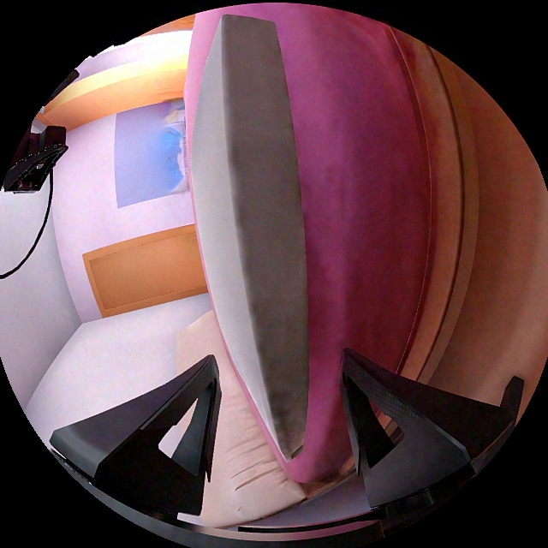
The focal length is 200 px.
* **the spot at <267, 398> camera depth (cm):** 6.7
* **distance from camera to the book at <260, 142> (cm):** 4.1
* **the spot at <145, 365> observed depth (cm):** 124.8
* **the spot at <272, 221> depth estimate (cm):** 4.8
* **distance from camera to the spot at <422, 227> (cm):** 14.2
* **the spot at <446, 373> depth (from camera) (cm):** 36.1
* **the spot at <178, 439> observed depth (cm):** 68.4
